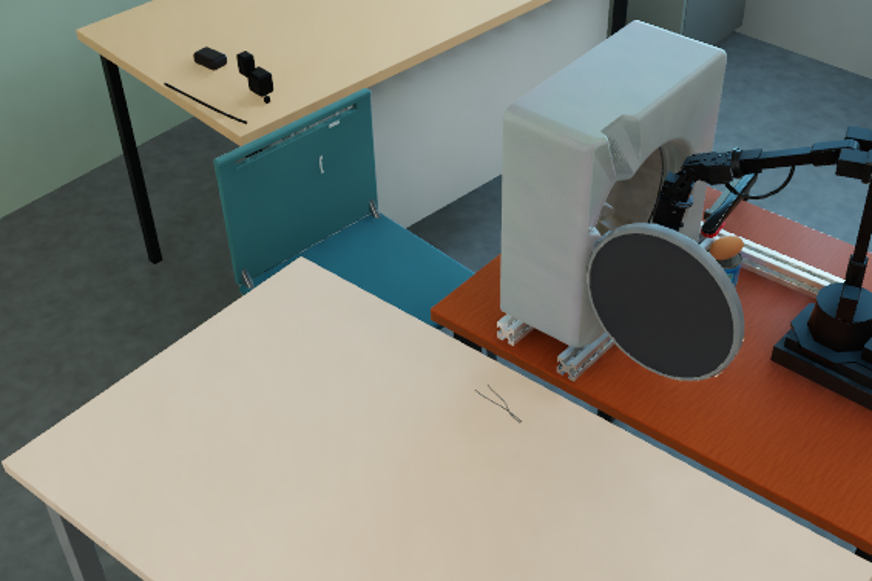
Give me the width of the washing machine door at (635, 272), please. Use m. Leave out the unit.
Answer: 0.28
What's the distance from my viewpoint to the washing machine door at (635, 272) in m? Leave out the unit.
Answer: 1.82
